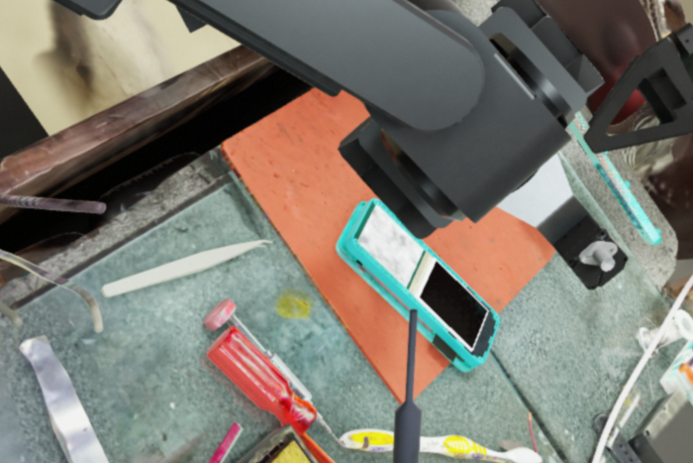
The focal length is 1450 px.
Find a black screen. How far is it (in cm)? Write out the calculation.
Location: (443, 286)
Edge pixels: (423, 276), (480, 331)
Apparent size = √((480 − 423)² + (331 − 276)²) = 79 px
Actual size ≈ 5.4 cm
Distance = focal length × actual size ÷ apparent size = 1450 × 5.4 ÷ 79 = 99.1 cm
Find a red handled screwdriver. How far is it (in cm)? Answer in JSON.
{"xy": [251, 368], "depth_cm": 80.8}
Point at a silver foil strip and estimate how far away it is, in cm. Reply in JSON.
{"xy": [69, 434], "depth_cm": 72.9}
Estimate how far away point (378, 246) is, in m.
0.93
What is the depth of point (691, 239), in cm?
181.4
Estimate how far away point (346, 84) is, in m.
0.57
